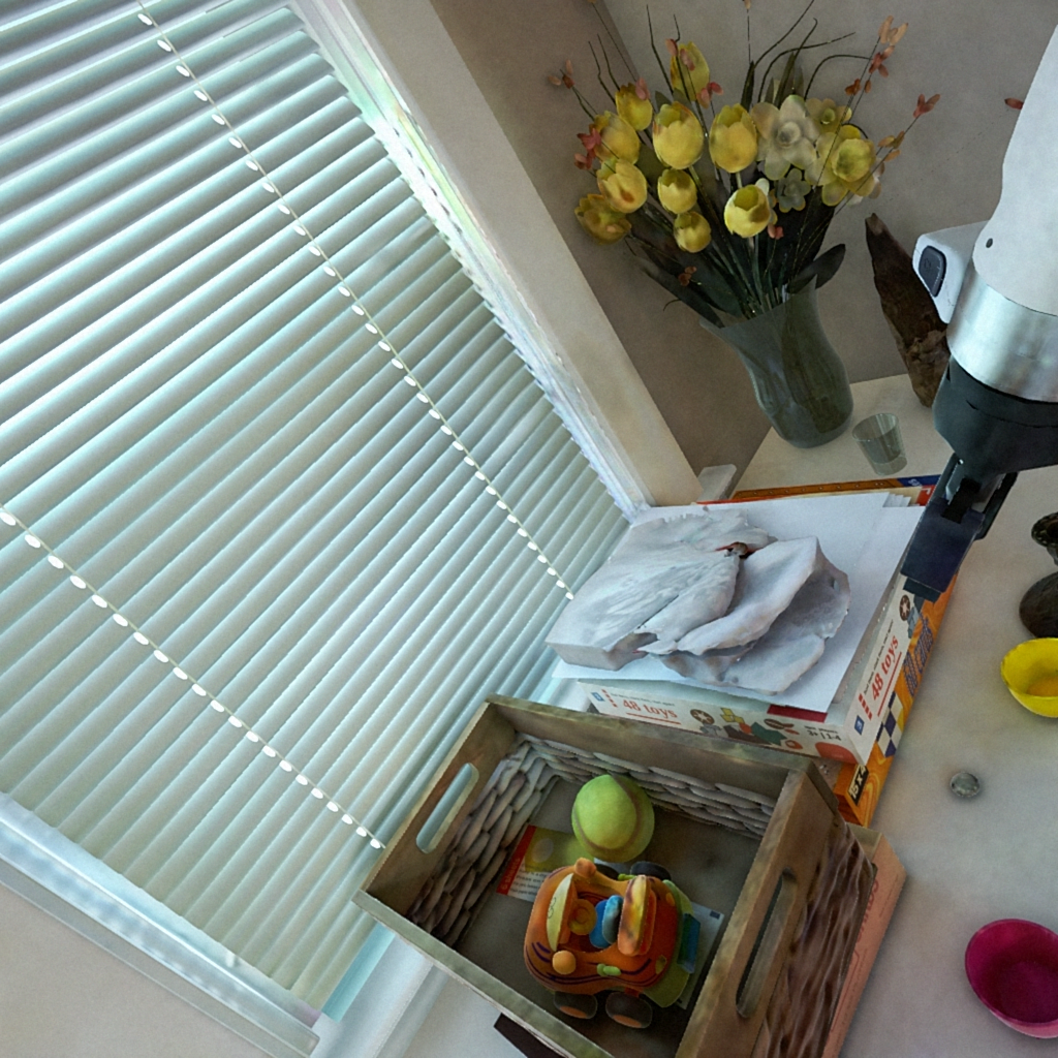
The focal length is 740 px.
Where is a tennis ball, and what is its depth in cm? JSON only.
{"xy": [609, 801], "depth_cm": 55.3}
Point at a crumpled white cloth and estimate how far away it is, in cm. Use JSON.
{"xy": [684, 580], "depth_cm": 65.8}
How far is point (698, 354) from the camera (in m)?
0.988
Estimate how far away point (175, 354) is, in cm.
55.5
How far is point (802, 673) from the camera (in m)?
0.558
